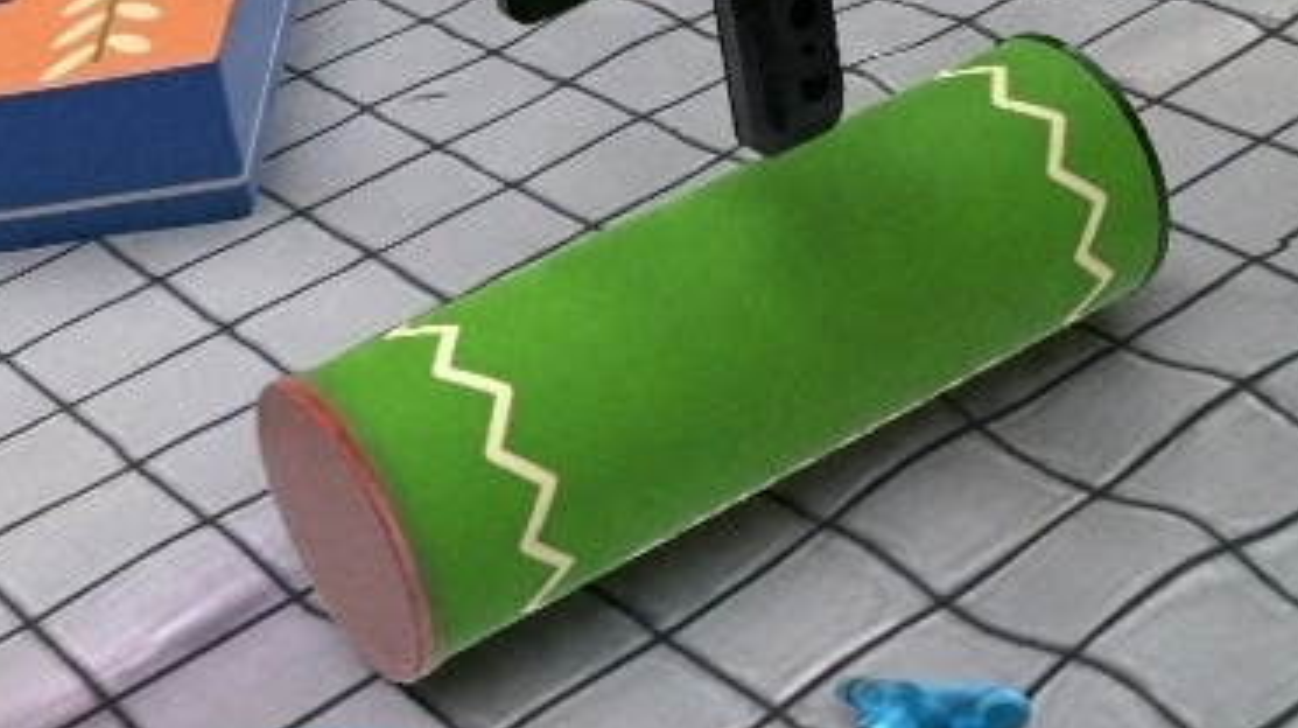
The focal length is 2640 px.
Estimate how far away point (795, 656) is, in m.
0.53
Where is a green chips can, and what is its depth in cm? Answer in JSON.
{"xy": [558, 481], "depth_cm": 53.2}
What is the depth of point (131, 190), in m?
0.74
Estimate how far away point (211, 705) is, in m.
0.56
